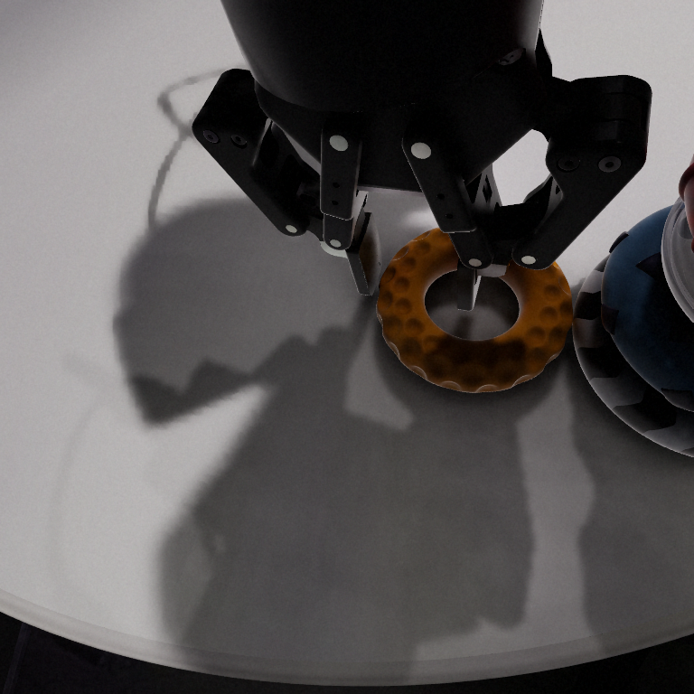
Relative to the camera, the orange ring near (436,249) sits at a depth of 9 in.
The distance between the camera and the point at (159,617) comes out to 8 in.
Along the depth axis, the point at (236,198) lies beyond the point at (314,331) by 2 in.
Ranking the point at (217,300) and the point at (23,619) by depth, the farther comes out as the point at (217,300).
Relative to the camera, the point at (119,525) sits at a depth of 8 in.
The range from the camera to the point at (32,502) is 9 in.
